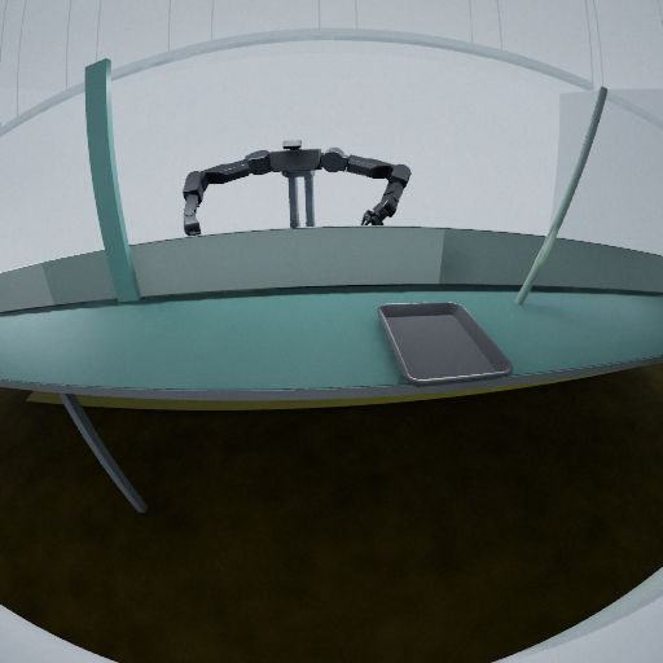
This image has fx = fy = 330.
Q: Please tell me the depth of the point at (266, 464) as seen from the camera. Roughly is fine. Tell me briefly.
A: Roughly 57 inches from the viewpoint.
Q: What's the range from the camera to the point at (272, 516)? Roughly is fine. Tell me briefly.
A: The point at (272, 516) sits about 48 inches away.
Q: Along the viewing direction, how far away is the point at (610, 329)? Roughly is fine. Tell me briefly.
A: The camera is 36 inches from the point at (610, 329).
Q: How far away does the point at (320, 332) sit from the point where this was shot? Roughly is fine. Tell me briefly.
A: 37 inches.
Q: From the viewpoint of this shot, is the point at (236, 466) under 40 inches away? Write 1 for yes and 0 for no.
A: 0
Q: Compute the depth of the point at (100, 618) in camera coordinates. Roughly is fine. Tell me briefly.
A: Roughly 27 inches.
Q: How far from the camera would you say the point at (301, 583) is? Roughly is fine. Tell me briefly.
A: Around 37 inches.
